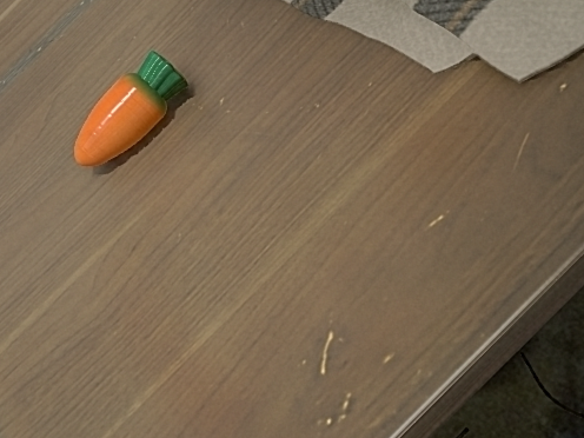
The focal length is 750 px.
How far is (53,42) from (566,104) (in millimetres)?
431

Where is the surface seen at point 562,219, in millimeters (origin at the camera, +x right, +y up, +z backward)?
(120, 1, -352)

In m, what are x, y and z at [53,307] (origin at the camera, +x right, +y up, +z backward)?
(-0.150, -0.056, -0.469)

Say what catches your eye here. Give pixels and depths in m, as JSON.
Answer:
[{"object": "orange toy carrot", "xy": [124, 120], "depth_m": 0.482}]

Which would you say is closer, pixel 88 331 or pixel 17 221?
pixel 88 331

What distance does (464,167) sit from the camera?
15.24 inches

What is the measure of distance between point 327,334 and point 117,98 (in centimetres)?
21.6

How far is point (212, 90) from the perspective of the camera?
0.502 metres

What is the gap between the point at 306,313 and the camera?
0.387 metres

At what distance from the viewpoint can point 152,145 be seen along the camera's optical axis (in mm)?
502

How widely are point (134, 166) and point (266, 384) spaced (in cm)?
19.2

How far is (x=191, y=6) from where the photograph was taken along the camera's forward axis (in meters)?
0.560

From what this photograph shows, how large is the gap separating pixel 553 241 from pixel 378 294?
8.3cm

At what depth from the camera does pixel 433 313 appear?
35.8 cm

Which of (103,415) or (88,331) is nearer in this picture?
(103,415)

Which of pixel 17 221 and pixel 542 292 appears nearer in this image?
pixel 542 292

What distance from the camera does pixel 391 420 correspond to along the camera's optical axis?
34.3 cm

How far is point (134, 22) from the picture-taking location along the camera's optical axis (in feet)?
1.918
